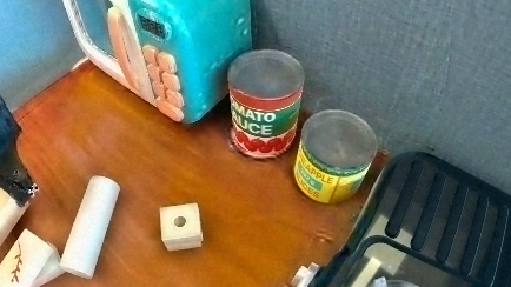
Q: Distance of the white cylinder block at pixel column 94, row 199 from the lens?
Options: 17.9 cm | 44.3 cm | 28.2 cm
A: 28.2 cm
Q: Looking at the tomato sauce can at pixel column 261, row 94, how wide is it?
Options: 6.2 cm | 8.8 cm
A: 6.2 cm
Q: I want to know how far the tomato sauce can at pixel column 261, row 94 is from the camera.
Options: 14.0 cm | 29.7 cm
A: 29.7 cm
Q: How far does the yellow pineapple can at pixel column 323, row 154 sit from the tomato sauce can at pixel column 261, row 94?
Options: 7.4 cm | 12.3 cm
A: 7.4 cm
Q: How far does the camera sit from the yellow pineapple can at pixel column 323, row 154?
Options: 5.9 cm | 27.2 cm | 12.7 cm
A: 27.2 cm
